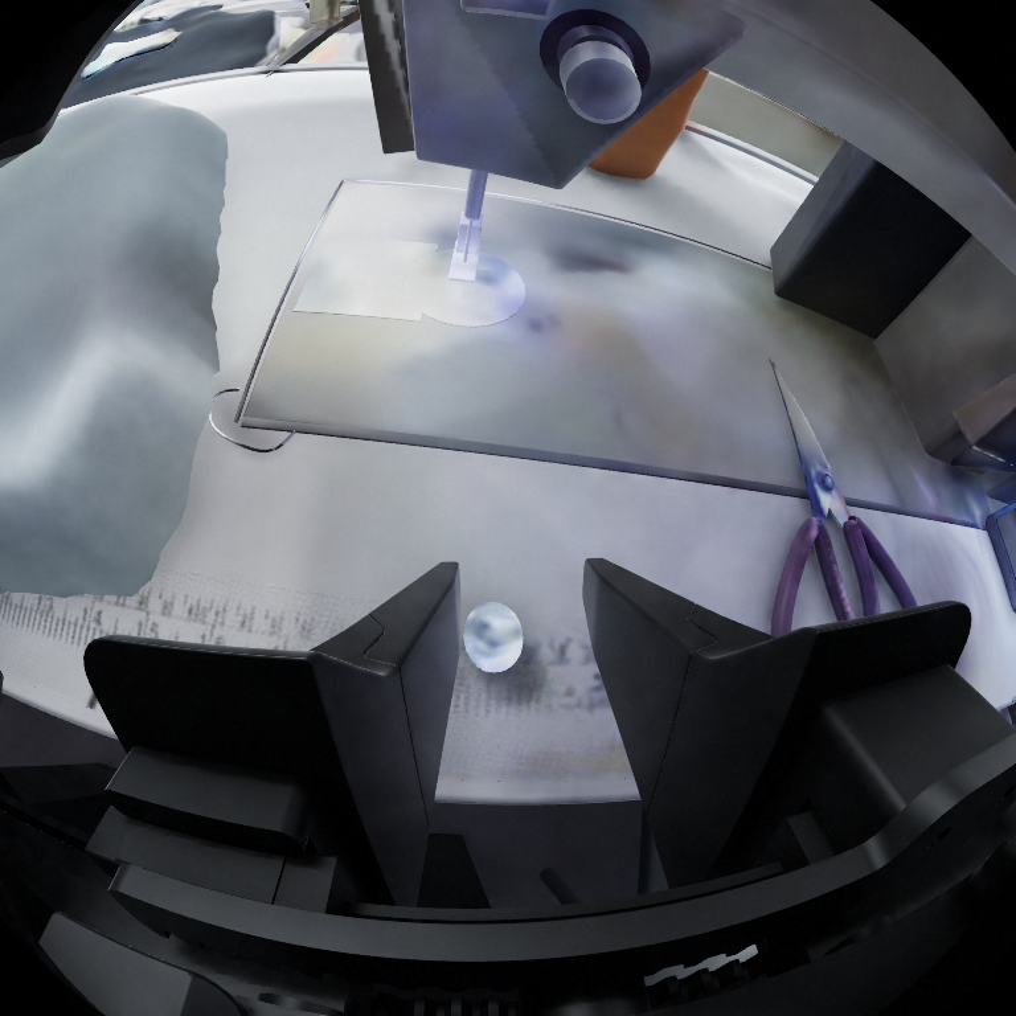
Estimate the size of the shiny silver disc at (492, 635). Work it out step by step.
Actual size ~ 2.1 cm
Opposite edges: (492, 602), (492, 671)
Size in the image = 671 - 602 = 69 px
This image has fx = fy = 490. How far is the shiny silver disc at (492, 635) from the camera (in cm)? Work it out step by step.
Distance from the camera = focal length * actual size / size in the image = 490 * 2.1 / 69 = 14.9 cm
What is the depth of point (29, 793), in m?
0.331
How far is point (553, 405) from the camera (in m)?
0.188
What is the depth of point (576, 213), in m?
0.250
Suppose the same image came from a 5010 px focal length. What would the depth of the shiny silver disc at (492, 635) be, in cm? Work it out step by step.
Distance from the camera = focal length * actual size / size in the image = 5010 * 2.1 / 69 = 152.5 cm
